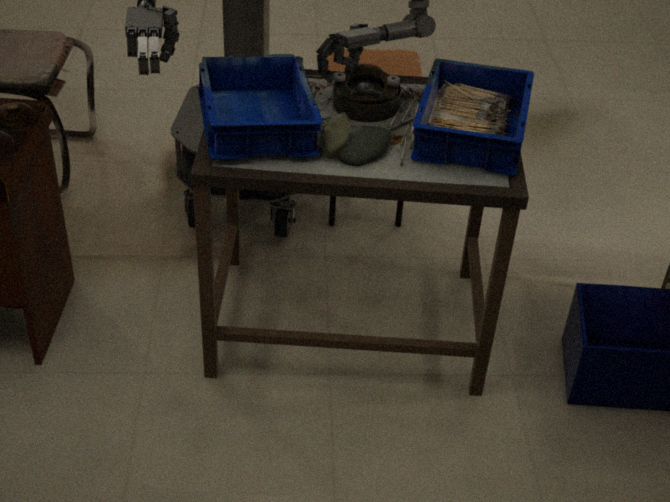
How far is the blue crate at (264, 117) away from the chair at (23, 62)? 4.3 feet
Depth reading at the chair at (23, 62)? 11.9 feet
Distance between the brushes at (477, 118) and point (95, 172) please 6.0 feet
Give the depth of point (446, 309) relative to the camera. 11.2 feet
Could you estimate how far the blue crate at (264, 117) is from the camera? 9.2 feet
Depth to the brushes at (477, 118), please. 9.2 feet
Which is the closer of the two, point (603, 155) or point (366, 128)? point (366, 128)
Between point (48, 71) and point (53, 291), what's the distance? 3.0 feet
